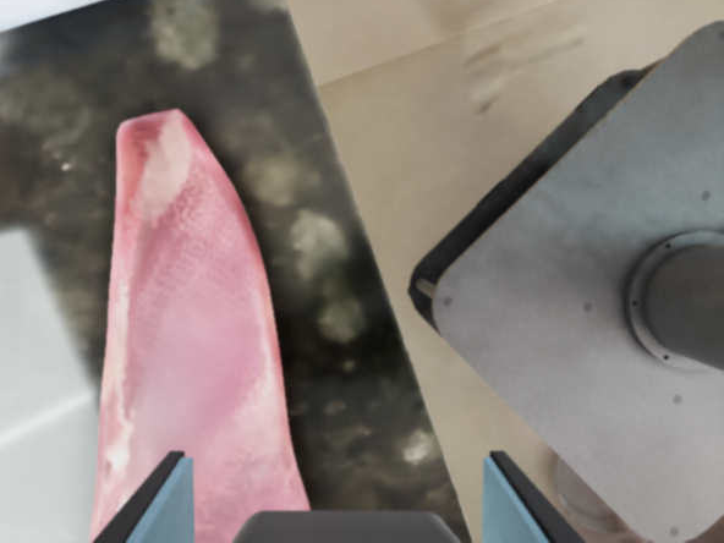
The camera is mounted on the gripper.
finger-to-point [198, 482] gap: 5.1 centimeters.
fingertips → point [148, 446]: 6.7 centimeters.
